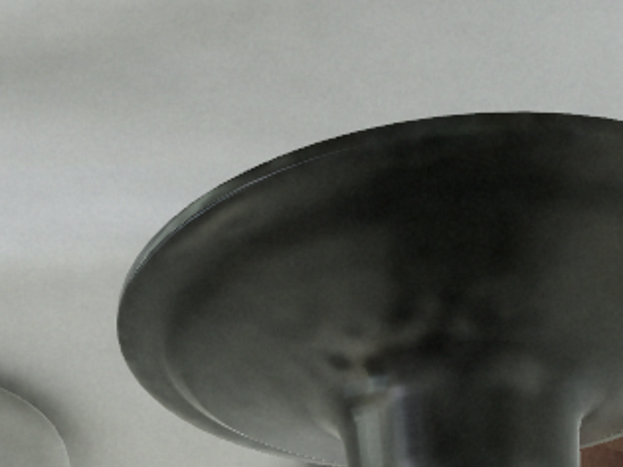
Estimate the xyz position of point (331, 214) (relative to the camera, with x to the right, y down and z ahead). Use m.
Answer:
(0.002, -0.002, 0.150)

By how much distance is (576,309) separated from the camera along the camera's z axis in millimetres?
160

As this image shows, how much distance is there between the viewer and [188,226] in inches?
6.12

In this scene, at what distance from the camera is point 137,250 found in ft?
0.81

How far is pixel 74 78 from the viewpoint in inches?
10.46

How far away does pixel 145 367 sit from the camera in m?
0.19

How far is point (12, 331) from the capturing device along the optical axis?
0.26 metres

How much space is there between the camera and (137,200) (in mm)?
246

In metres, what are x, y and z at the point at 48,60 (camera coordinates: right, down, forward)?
(-0.055, -0.036, 0.269)

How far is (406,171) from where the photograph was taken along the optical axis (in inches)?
5.74

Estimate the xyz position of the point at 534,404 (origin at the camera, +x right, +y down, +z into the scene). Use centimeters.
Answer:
(2.9, 2.2, 16.2)

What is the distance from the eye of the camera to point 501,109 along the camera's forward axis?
261mm
